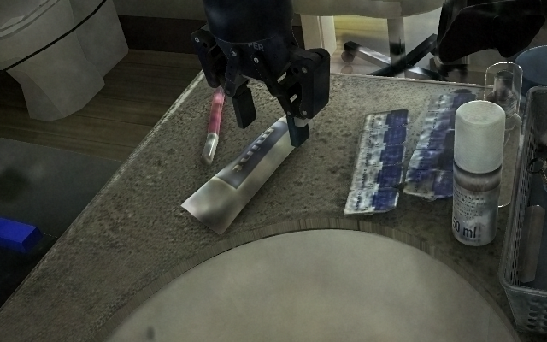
### Tell me if the blue white pack seen at column 382, row 146 is nearer to the camera than 40 cm. True or false?
False.

### Between the blue white pack seen at column 382, row 146 and the toothpaste tube seen at column 267, row 153, what's the distance?
11.0 cm.

### What is the distance between the camera and pixel column 429, row 88?
70.0 cm.

### Which is further into the scene, pixel column 392, row 173 or the lip gloss seen at column 213, row 129?
The lip gloss seen at column 213, row 129.

### Report the depth value at the toothpaste tube seen at column 267, row 153.
62.6 cm.

### How far into the scene is the small white bottle seen at column 478, row 193, counting from the camera?
48.3 cm.

